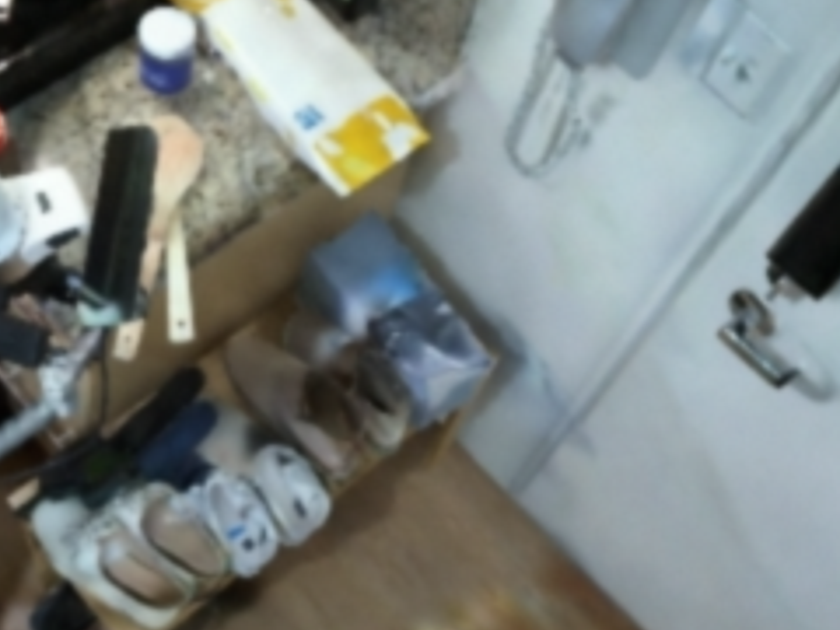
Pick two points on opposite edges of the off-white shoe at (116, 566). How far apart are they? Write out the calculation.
Actual size ~ 23.2 cm
Edge pixels: (38, 504), (174, 612)
Size in the image = sqrt((174 - 38)**2 + (612 - 504)**2) = 174 px
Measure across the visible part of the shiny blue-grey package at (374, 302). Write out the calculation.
Actual size ~ 29.5 cm
Edge pixels: (324, 241), (458, 405)
Size in the image = sqrt((458 - 324)**2 + (405 - 241)**2) = 212 px
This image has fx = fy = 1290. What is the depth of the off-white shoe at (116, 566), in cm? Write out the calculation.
Depth = focal length * actual size / size in the image = 1290 * 23.2 / 174 = 172.0 cm
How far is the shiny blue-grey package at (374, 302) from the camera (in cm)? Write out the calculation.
Depth = focal length * actual size / size in the image = 1290 * 29.5 / 212 = 179.5 cm
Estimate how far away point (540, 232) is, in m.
1.747
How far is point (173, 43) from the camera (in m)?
1.482
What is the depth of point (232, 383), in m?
1.831
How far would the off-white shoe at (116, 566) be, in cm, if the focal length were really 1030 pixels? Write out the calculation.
Depth = focal length * actual size / size in the image = 1030 * 23.2 / 174 = 137.3 cm
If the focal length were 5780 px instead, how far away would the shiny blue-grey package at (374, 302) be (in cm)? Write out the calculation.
Depth = focal length * actual size / size in the image = 5780 * 29.5 / 212 = 804.3 cm
